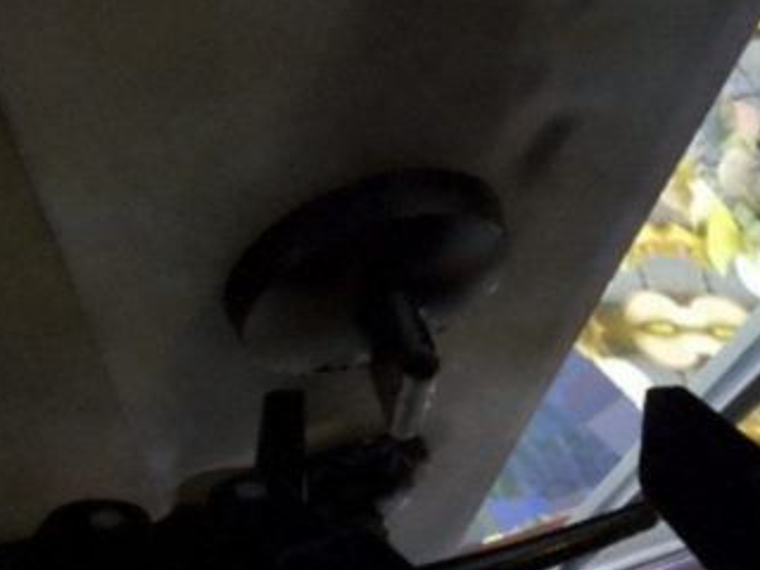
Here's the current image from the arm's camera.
Report the distance point x=81, y=480 lies ahead of the fingertips along the gripper's heading. [inches]
=> about 2.8 inches
How far the fingers are from point x=193, y=243, in inches?
=> about 2.5 inches
Which way should the end effector shift to line up with point x=241, y=457, left or right?
=> left
Sideways adjustment for point x=81, y=480, in inches?
=> 3.7 inches left
In the end effector frame, what up/down move lines me up with point x=241, y=457, in inches?
=> 2.0 inches down
gripper pushed 6.2 inches where it points... still short of point x=241, y=457?
=> no
